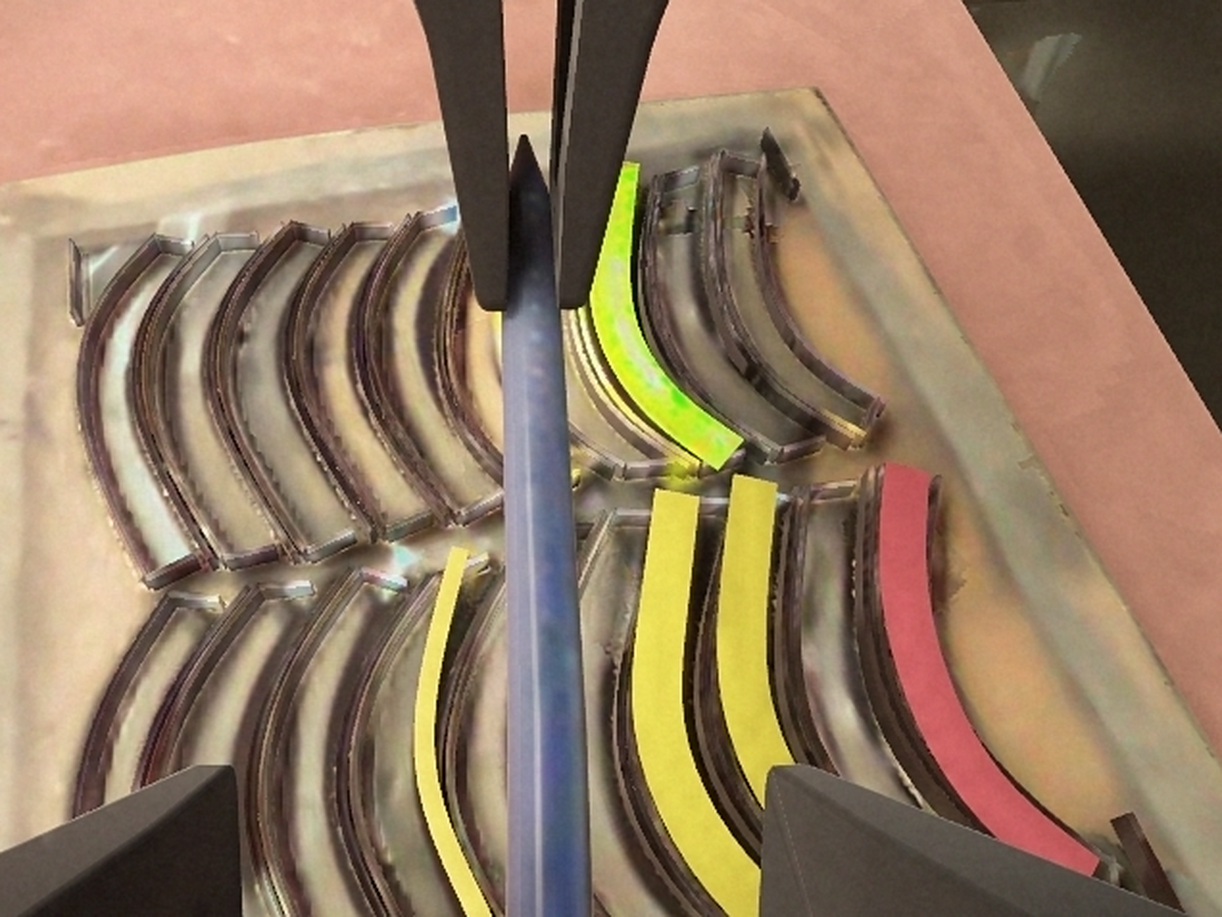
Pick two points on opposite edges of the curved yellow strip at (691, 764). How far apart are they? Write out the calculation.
Real span ≈ 6.6 cm
Opposite edges: (651, 520), (713, 897)
Apparent span = √((713 − 651)² + (897 − 520)²) = 382 px
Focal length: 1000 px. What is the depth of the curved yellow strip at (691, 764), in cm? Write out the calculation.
Distance = focal length × real span / apparent span = 1000 × 6.6 / 382 = 17.3 cm
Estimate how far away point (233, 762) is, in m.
0.181
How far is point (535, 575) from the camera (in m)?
0.101
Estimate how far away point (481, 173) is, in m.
0.110
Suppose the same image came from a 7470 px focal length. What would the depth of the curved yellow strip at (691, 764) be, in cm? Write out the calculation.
Distance = focal length × real span / apparent span = 7470 × 6.6 / 382 = 129.1 cm
